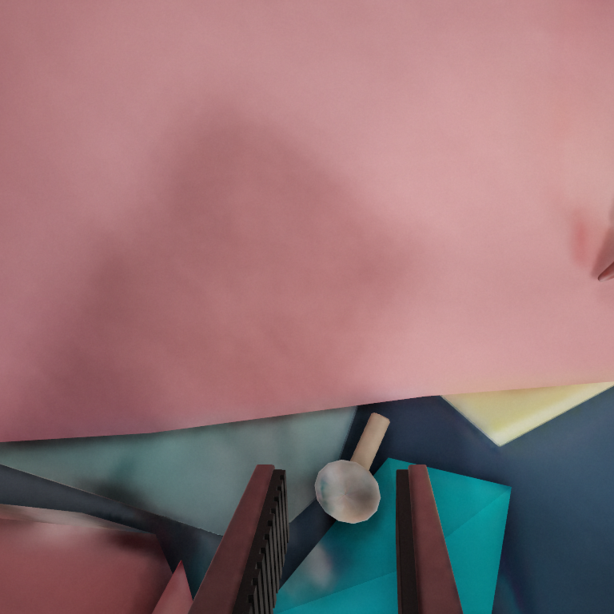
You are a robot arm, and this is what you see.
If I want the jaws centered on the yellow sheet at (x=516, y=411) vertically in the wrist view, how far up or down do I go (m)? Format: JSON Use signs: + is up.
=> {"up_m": 0.011}
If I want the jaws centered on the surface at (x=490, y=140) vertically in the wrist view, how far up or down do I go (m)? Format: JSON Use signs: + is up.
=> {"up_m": 0.084}
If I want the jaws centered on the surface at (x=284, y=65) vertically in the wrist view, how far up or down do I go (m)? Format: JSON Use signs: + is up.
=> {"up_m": 0.106}
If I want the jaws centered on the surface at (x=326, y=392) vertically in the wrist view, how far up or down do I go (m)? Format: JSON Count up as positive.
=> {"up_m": 0.016}
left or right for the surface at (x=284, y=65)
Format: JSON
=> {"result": "left"}
